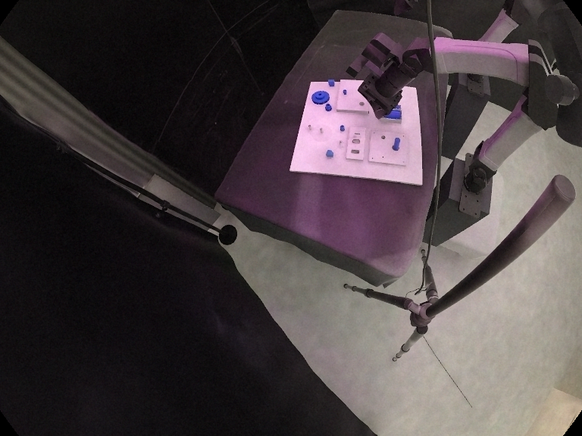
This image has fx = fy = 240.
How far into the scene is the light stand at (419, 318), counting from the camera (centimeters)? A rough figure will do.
41 cm.

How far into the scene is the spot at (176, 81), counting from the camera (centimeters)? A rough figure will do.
82 cm.

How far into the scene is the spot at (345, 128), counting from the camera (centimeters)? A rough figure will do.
70 cm.

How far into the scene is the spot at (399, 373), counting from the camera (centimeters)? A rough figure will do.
104 cm.

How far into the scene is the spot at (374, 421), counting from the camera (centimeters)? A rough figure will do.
98 cm.

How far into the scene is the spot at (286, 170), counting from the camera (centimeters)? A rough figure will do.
71 cm.

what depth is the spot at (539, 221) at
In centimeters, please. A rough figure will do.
11 cm.

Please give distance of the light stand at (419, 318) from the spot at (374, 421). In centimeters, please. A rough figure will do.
The distance is about 115 cm.

